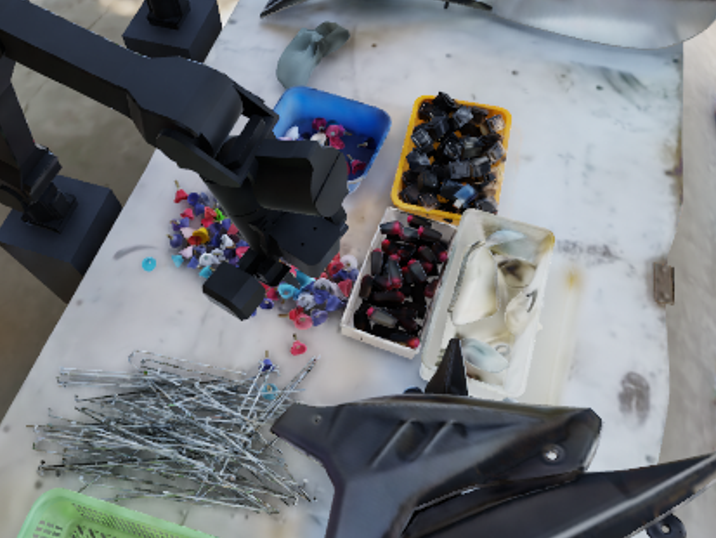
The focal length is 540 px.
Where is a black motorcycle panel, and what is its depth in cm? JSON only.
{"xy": [377, 471], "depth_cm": 55.8}
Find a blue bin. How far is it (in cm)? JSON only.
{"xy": [338, 108], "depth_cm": 86.2}
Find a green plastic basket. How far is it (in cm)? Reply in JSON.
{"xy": [56, 507], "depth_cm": 62.2}
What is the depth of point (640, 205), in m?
0.79
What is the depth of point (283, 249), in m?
0.51
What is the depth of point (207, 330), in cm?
75.7
